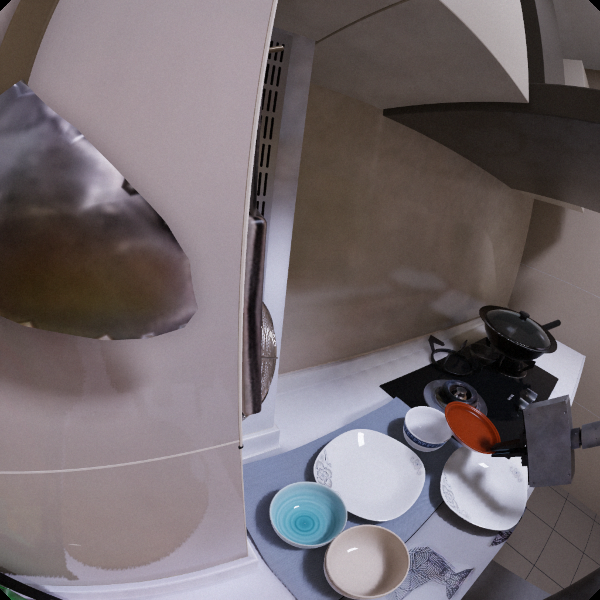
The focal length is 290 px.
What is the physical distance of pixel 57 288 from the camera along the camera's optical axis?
0.209ft

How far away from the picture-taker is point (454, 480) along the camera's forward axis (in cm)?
44.7

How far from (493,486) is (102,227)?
28.32 inches

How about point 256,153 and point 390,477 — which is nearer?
point 256,153

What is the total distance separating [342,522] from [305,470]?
0.495ft

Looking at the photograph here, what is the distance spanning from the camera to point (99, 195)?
0.199ft

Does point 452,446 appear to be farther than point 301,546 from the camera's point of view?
Yes

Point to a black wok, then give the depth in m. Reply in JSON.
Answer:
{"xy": [524, 353], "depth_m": 0.755}

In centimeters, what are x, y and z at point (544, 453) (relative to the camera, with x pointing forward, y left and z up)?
(30.5, -40.8, -25.6)

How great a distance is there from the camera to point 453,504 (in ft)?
1.256

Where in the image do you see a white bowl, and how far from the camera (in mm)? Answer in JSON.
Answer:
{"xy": [423, 432], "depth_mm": 588}

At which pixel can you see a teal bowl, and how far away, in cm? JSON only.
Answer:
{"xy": [309, 514], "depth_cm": 38.9}

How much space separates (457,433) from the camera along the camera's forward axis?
444 millimetres

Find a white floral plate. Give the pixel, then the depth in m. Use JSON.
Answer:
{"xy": [504, 494], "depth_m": 0.394}

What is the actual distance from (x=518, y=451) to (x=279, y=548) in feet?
1.447

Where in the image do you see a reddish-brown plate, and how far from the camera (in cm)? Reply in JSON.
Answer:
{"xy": [459, 416], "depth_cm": 49.5}

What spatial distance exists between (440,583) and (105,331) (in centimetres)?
55.5

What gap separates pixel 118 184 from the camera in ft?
0.212

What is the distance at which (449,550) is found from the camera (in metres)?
0.312

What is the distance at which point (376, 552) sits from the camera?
0.320 meters

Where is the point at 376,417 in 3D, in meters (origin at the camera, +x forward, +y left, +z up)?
(0.645, -0.187, -0.287)

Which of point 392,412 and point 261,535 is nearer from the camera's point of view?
point 261,535

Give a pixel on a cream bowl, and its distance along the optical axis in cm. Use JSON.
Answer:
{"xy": [358, 551], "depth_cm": 32.5}
